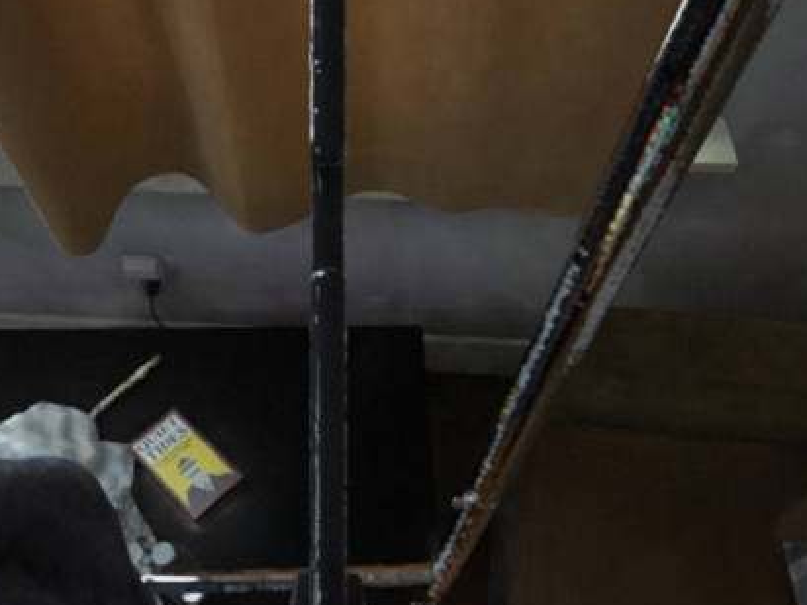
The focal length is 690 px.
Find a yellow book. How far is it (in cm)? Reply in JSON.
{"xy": [173, 445], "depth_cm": 118.2}
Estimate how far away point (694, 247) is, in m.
1.34
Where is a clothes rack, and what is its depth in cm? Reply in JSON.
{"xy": [706, 57], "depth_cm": 17.5}
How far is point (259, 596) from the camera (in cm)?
107.7
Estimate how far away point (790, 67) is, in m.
1.00
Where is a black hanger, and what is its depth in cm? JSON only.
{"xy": [332, 418], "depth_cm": 13.1}
